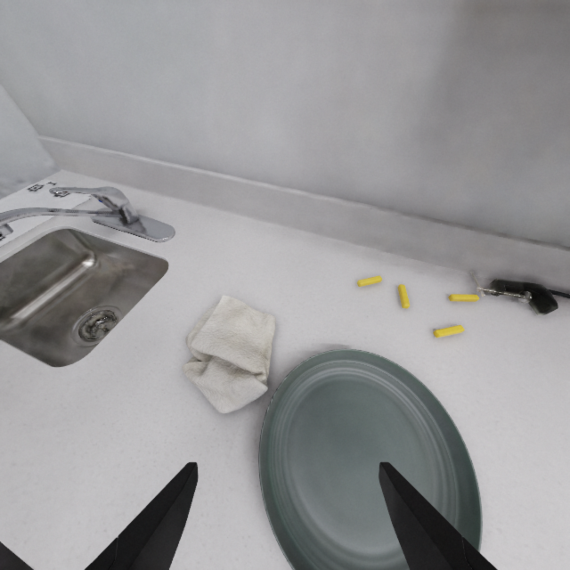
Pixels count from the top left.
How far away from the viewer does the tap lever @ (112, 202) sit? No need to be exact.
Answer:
49 centimetres.
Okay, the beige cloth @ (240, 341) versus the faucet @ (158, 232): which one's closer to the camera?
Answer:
The beige cloth.
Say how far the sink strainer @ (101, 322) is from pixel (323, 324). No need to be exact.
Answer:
60 centimetres.
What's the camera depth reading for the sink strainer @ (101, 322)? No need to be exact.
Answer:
60 centimetres.
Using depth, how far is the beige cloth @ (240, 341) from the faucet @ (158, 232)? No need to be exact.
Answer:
37 centimetres.
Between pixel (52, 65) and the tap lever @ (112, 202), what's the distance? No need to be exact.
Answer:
34 centimetres.
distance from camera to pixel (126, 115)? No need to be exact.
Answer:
52 centimetres.
